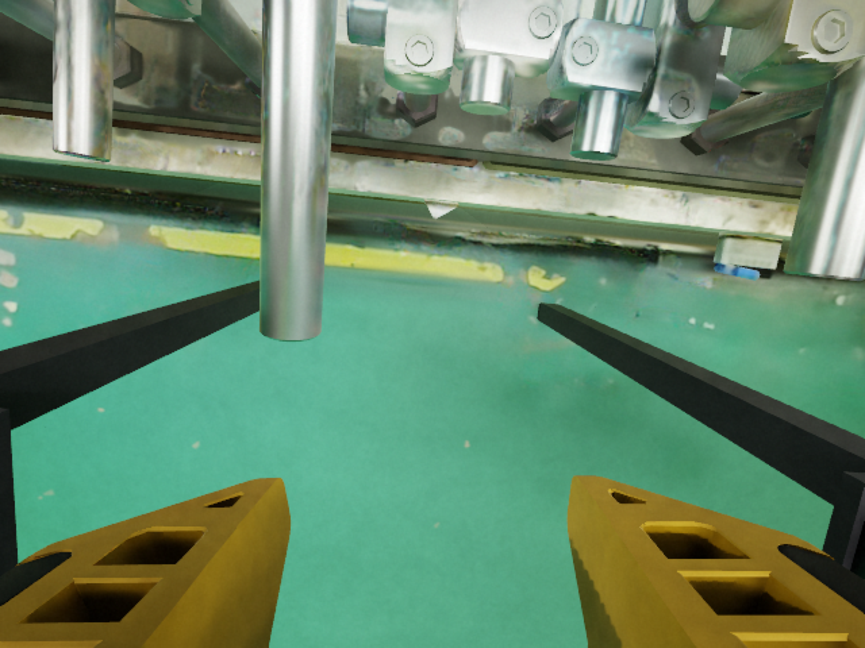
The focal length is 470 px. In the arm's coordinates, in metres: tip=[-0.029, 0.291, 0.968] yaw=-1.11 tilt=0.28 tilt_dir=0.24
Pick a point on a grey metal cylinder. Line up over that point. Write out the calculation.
Grey metal cylinder: at (295, 50)
Going straight down, the gripper lands at: (409, 261)
Offset right in the picture: about -0.039 m
Offset up in the picture: about 0.111 m
Picture right, in the arm's axes = (cos(yaw), sin(yaw)) = (cos(-1.11), sin(-1.11)) = (0.445, -0.896)
Picture up, in the arm's axes = (-sin(yaw), cos(yaw)) = (0.896, 0.445)
Move = offset right * picture right + offset up * picture up = -0.039 * (0.445, -0.896) + 0.111 * (0.896, 0.445) = (0.082, 0.084) m
Target = tip + move = (-0.029, 0.291) + (0.082, 0.084) = (0.053, 0.375) m
Length of the move = sqrt(0.082^2 + 0.084^2) = 0.117 m
Lined up to begin with (within 0.02 m)? 0.117 >= 0.02, so no
